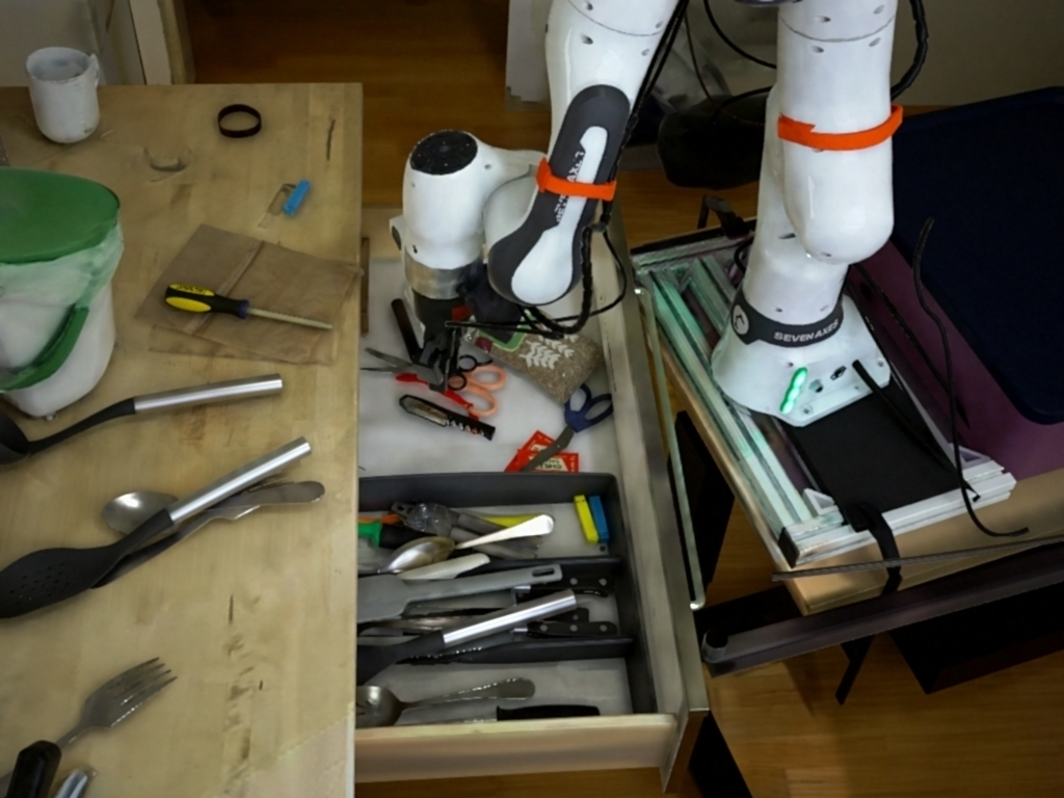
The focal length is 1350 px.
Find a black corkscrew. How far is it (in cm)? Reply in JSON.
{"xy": [445, 416], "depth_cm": 169.5}
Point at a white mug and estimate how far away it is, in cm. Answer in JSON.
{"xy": [74, 100], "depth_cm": 166.3}
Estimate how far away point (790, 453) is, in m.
1.659
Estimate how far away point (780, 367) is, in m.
1.594
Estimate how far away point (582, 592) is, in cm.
153.2
